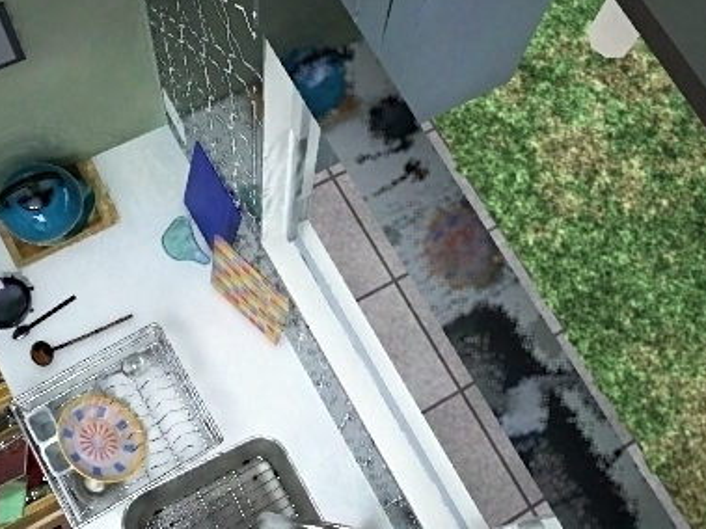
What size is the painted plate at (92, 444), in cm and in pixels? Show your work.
True size ≈ 21.5 cm
Edges: (68, 406), (133, 472)
Size in pixels = √((133 - 68)² + (472 - 406)²) = 93 px
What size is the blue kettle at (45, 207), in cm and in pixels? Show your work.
True size ≈ 20.1 cm
Edges: (4, 179), (74, 226)
Size in pixels = √((74 - 4)² + (226 - 179)²) = 84 px
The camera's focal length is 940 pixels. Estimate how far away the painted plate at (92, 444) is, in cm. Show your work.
Depth = focal length · true size / size in pixels = 940 · 21.5 / 93 = 217.3 cm
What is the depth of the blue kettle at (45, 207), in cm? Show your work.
Depth = focal length · true size / size in pixels = 940 · 20.1 / 84 = 224.9 cm
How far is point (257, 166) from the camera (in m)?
1.78
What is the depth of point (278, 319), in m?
2.26
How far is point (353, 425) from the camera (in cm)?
215.0
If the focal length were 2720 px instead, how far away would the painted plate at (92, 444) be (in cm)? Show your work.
Depth = focal length · true size / size in pixels = 2720 · 21.5 / 93 = 628.8 cm
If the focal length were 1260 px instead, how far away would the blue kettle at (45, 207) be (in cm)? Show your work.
Depth = focal length · true size / size in pixels = 1260 · 20.1 / 84 = 301.5 cm
